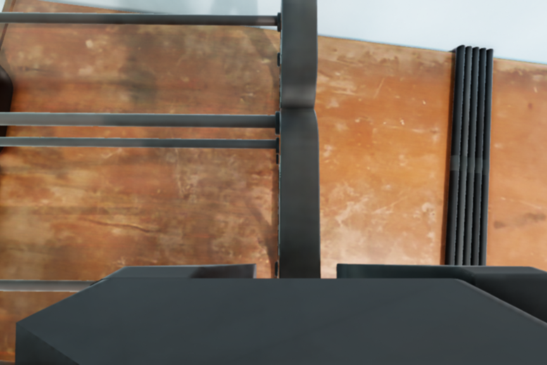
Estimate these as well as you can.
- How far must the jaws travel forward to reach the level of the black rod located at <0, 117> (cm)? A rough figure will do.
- 4 cm
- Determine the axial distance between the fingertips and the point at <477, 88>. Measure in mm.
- 203 mm
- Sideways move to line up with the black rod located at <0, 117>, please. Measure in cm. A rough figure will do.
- 22 cm to the left
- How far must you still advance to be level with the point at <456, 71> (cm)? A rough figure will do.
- 21 cm
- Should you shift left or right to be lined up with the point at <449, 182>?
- Right
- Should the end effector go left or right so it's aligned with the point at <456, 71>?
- Right
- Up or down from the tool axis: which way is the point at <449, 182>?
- Up
